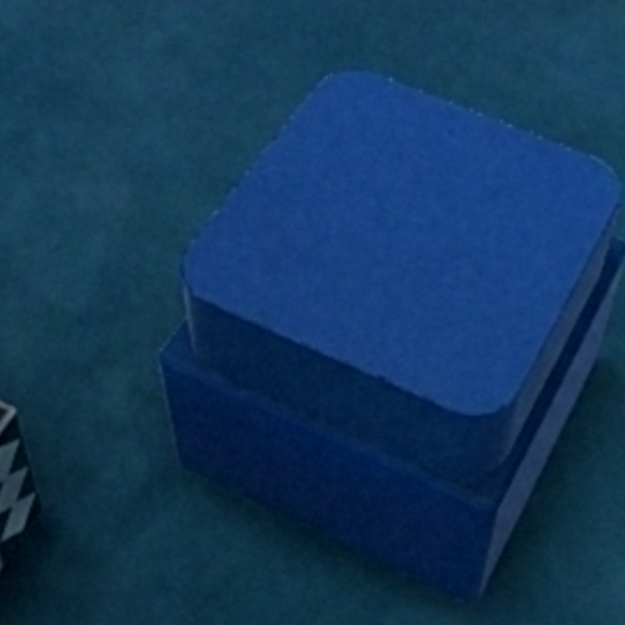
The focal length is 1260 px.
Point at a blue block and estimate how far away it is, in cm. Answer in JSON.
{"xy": [377, 347], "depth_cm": 19.7}
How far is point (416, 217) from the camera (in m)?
0.213
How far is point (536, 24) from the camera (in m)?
0.333
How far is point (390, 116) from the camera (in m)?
0.228
